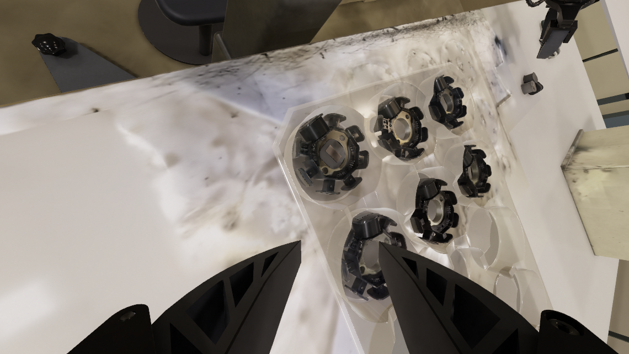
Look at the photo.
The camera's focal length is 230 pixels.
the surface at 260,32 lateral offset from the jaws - 0.10 m left
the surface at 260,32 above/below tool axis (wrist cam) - 0.19 m up
